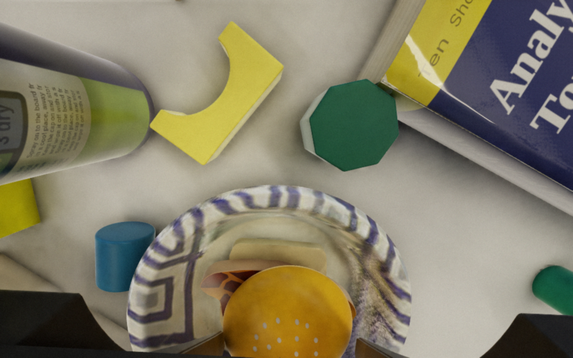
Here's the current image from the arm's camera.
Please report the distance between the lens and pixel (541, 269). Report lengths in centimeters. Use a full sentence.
Looking through the camera, pixel (541, 269) is about 18.1 cm away.
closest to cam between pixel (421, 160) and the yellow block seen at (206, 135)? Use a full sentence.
The nearer to the camera, of pixel (421, 160) and the yellow block seen at (206, 135), is the yellow block seen at (206, 135).
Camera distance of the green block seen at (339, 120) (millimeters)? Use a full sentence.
From the viewpoint of this photo, the green block seen at (339, 120) is 108 mm away.
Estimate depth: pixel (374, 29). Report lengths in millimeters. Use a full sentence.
From the lens, pixel (374, 29) is about 139 mm away.
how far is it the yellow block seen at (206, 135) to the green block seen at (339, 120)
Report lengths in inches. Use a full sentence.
distance from the yellow block seen at (206, 135) to the green block seen at (339, 120) is roughly 2.4 in
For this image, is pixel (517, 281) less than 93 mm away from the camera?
no
